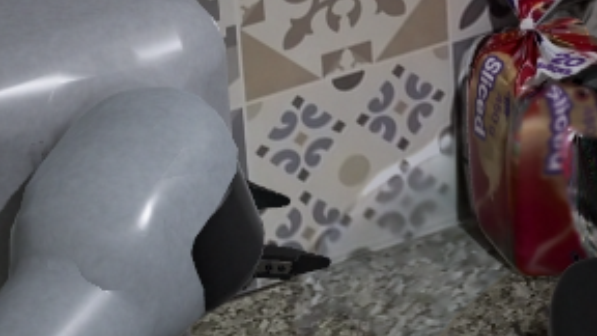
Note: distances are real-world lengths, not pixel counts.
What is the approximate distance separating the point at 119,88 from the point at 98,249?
139 mm

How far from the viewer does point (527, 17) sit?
3244 mm

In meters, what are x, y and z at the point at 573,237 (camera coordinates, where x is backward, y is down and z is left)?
(-3.269, 0.055, -0.217)

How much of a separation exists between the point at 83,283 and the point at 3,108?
0.475ft

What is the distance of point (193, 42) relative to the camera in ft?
8.005

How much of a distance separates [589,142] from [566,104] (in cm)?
3.7

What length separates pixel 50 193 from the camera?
2.329 metres

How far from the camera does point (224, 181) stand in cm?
235.1

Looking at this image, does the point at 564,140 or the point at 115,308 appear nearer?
the point at 115,308

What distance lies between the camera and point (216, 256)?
93.13 inches

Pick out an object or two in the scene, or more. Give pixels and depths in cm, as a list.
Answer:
- red bread bag [546, 214]: 325.5 cm

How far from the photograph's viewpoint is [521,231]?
326.1cm

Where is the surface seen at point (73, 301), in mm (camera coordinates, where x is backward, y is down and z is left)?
(-2294, 74, 125)

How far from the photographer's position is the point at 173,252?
232.0 cm

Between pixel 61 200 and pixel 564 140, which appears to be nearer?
pixel 61 200

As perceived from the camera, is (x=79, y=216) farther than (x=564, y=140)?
No

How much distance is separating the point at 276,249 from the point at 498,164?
0.350 metres

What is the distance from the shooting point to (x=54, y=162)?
2349 millimetres
